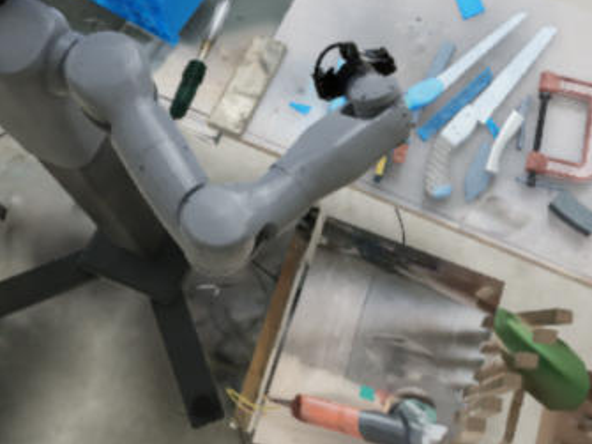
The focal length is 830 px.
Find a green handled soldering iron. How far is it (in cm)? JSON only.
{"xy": [181, 105], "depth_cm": 164.4}
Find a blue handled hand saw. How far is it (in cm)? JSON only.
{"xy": [433, 85], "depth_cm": 167.6}
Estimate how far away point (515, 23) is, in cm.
175.1
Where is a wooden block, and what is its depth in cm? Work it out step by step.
Location: (253, 82)
Edges: (222, 132), (272, 39)
Span in the image = sqrt((272 - 222)**2 + (132 - 39)**2) = 106 px
Real span ~ 22.6 cm
Distance from the camera = focal length * real span / span in the image = 830 * 22.6 / 106 = 177.0 cm
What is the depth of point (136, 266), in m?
2.217
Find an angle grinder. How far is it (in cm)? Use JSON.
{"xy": [396, 428], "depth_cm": 172.6}
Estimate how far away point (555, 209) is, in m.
1.626
